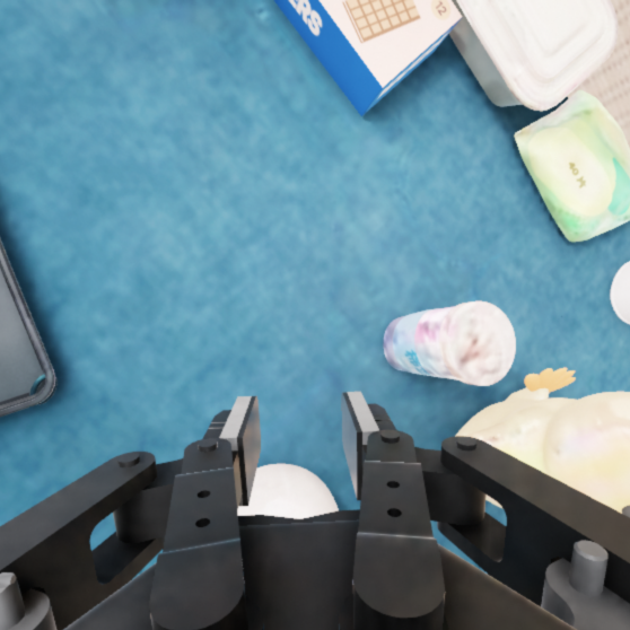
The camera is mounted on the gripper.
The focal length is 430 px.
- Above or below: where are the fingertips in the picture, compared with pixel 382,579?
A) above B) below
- A
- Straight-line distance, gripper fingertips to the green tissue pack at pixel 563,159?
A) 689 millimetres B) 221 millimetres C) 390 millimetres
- C
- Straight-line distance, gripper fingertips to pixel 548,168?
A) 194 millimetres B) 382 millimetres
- B
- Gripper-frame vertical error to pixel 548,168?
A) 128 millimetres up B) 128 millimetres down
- A
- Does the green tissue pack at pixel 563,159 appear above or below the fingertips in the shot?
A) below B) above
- B
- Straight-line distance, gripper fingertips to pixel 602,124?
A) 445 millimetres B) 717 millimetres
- A
